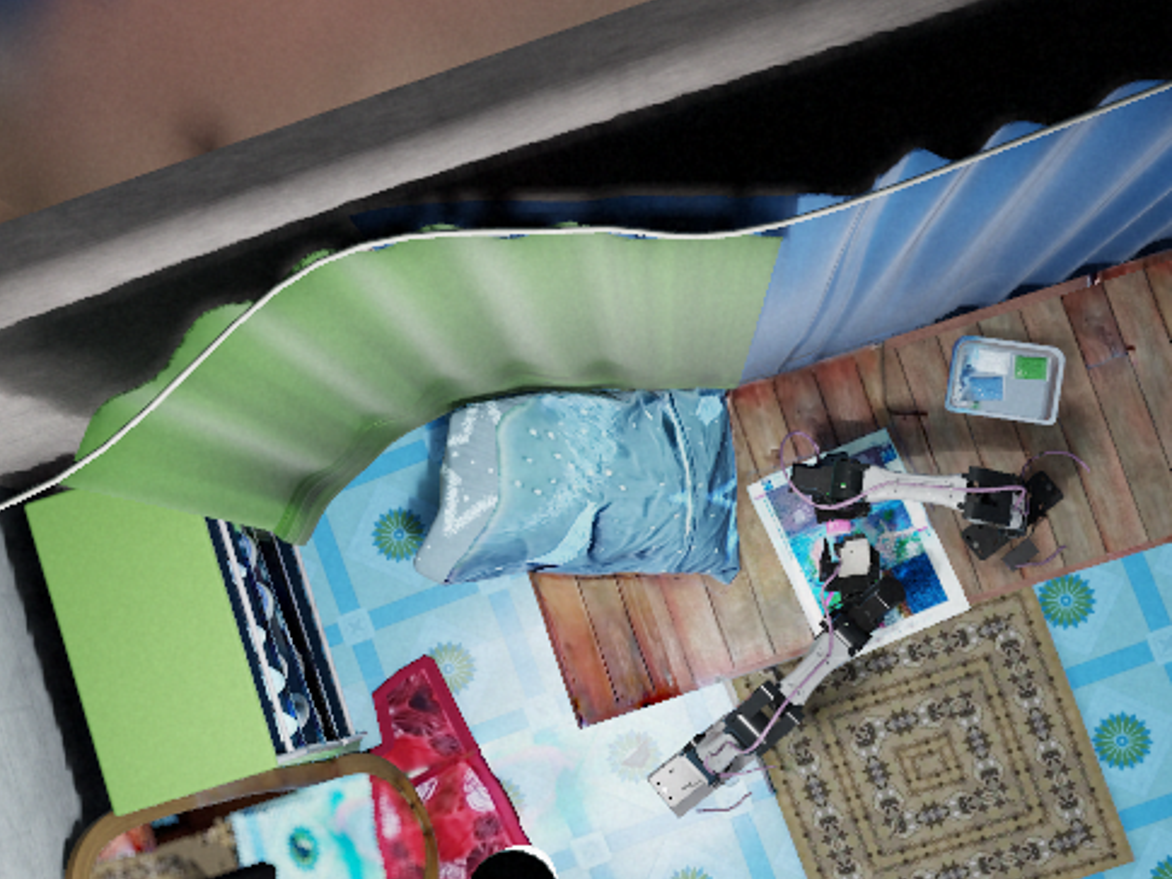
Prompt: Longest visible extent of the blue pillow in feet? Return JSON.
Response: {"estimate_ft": 1.9}

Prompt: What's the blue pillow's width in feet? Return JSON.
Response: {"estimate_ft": 1.2}

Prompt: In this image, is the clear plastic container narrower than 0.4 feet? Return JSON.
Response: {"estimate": false}

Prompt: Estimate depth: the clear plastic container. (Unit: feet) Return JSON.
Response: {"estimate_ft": 13.1}

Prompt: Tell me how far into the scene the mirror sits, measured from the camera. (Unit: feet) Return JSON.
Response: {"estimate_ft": 12.3}

